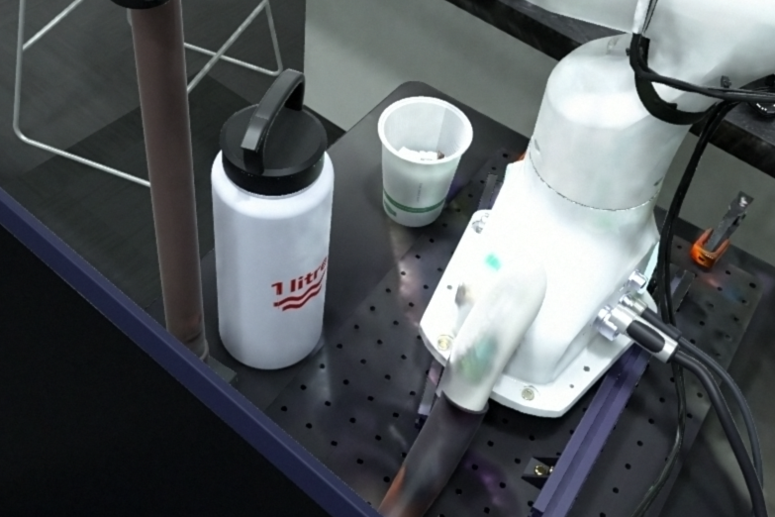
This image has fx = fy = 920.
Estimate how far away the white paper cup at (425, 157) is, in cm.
93.4
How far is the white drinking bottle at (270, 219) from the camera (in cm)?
69.0
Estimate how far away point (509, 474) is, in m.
0.740
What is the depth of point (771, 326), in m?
0.898
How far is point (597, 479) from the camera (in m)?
0.745
